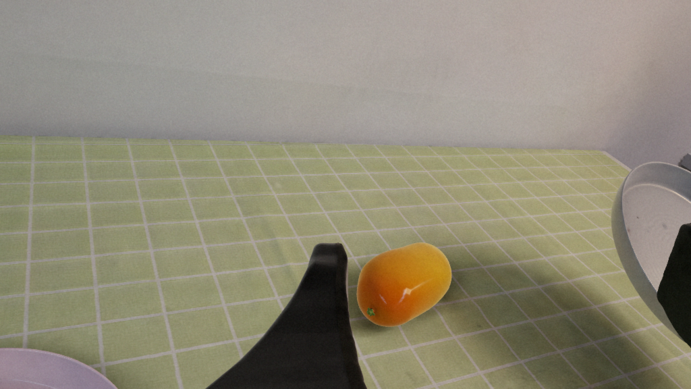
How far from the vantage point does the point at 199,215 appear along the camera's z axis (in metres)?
0.533

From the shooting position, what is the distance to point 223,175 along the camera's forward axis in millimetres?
603

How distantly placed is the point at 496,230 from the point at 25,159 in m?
0.533

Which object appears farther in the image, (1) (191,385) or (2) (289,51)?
(2) (289,51)

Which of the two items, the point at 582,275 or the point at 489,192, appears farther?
the point at 489,192

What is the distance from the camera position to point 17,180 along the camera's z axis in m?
0.511

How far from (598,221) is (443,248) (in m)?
0.283

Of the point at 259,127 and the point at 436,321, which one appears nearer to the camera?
the point at 436,321

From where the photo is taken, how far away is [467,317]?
0.497 m

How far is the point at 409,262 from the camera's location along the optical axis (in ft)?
1.493

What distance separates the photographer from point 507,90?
802mm

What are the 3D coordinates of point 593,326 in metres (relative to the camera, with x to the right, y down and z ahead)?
(0.251, 0.133, 0.530)

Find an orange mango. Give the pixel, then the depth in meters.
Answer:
(393, 282), 0.432 meters

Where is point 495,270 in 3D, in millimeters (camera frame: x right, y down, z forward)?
(164, 83, 572)

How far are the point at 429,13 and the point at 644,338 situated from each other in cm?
45.1

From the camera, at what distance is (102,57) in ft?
1.847

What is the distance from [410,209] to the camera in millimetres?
639

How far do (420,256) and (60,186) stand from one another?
35.9cm
